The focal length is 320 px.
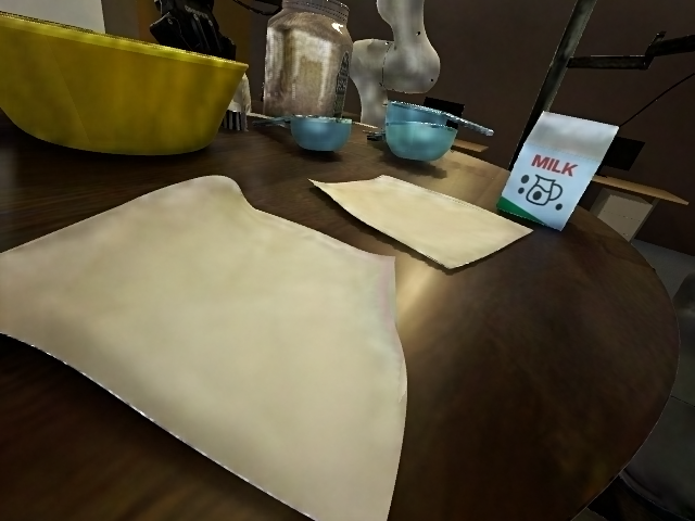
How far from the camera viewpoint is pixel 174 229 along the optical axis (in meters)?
0.121

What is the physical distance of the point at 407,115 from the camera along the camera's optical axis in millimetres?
439

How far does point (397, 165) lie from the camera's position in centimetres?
35.5

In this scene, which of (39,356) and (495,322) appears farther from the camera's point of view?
(495,322)

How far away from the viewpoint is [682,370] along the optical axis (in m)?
1.108

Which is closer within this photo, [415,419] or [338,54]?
[415,419]

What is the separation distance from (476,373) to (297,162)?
0.237m

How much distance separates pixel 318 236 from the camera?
158 millimetres

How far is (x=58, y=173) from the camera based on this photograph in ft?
0.554

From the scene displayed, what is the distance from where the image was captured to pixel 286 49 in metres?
0.417

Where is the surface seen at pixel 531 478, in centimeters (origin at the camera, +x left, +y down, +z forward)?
(-4.1, 4.9, 7.2)

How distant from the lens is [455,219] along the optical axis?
21.9 cm

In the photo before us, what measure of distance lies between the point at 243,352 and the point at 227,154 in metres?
0.221

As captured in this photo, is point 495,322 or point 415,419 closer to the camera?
point 415,419

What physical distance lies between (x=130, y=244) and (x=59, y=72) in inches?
5.14

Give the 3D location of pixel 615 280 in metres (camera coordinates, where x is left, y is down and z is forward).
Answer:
(-0.152, 0.011, 0.183)
